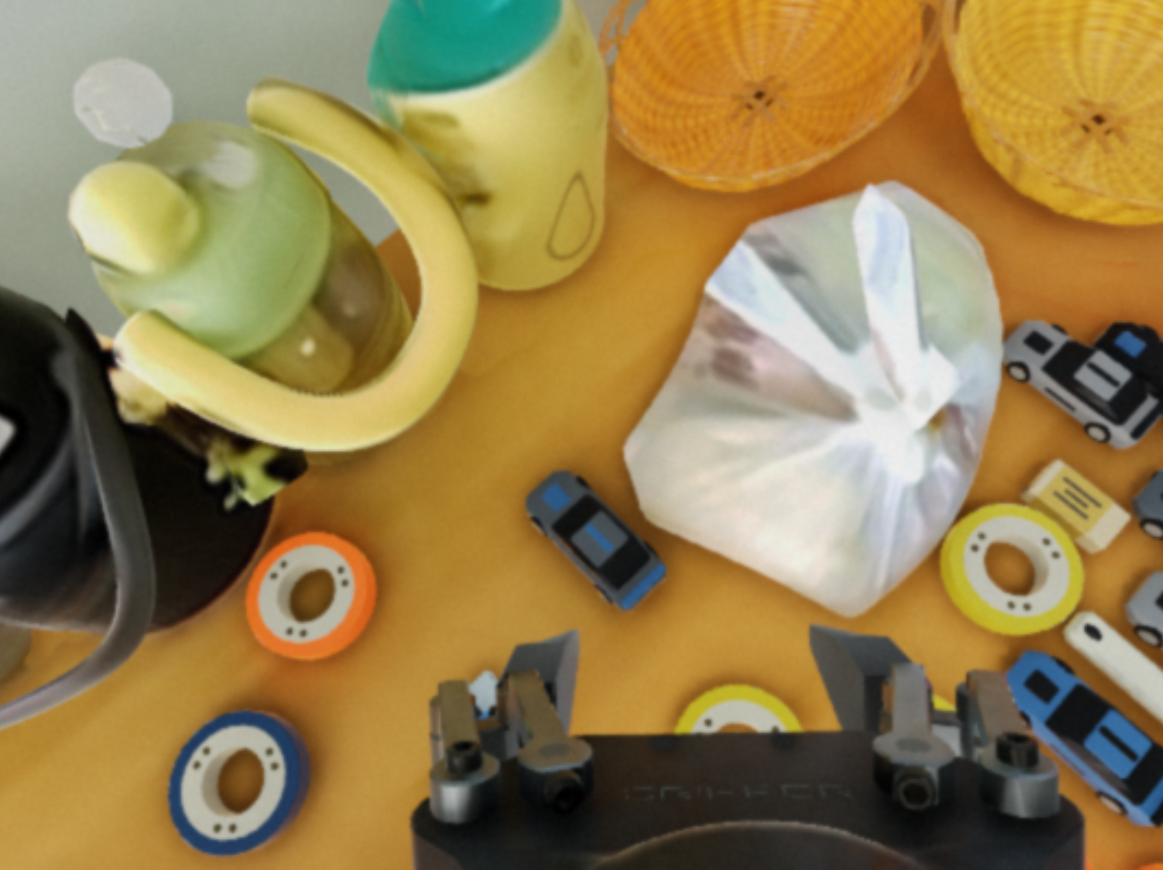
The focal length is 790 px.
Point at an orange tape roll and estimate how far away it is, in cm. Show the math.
Location: (308, 637)
Opposite edges: (247, 595), (374, 595)
Size in pixels = 374 − 247 = 127 px
Real size ≈ 5.4 cm
Distance = focal length × real size / size in pixels = 790 × 5.4 / 127 = 33.6 cm
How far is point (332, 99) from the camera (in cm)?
28.4
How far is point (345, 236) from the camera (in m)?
0.318
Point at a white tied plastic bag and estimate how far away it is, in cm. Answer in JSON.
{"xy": [860, 404], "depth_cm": 29.5}
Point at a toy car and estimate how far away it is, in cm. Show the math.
Location: (1059, 694)
Opposite edges: (1069, 765), (1117, 708)
Size in pixels = √((1117 − 1069)² + (765 − 708)²) = 75 px
Real size ≈ 2.8 cm
Distance = focal length × real size / size in pixels = 790 × 2.8 / 75 = 29.5 cm
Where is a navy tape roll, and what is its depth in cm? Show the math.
Location: (286, 788)
Opposite edges: (170, 783), (309, 783)
Size in pixels = 309 − 170 = 139 px
Real size ≈ 5.4 cm
Distance = focal length × real size / size in pixels = 790 × 5.4 / 139 = 30.7 cm
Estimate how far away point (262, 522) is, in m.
0.345
